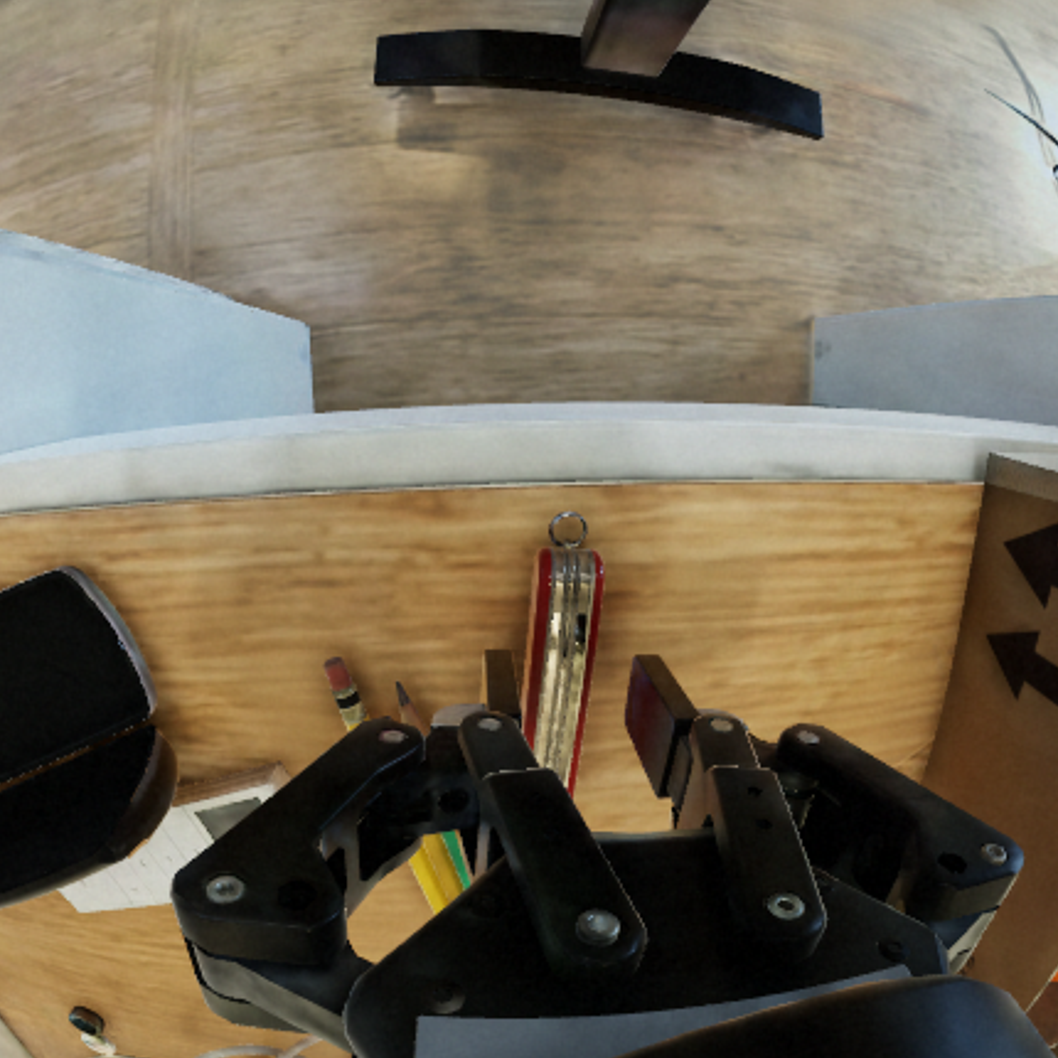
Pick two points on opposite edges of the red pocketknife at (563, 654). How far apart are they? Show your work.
True size ≈ 1.9 cm
Edges: (526, 650), (595, 658)
Apparent size = √((595 - 526)² + (658 - 650)²) = 69 px
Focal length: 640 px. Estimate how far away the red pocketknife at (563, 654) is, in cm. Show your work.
Depth = focal length · true size / apparent size = 640 · 1.9 / 69 = 17.6 cm
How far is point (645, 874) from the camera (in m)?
0.082
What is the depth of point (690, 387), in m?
0.874
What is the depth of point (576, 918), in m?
0.067
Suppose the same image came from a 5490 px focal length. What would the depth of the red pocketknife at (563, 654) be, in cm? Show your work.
Depth = focal length · true size / apparent size = 5490 · 1.9 / 69 = 151.2 cm
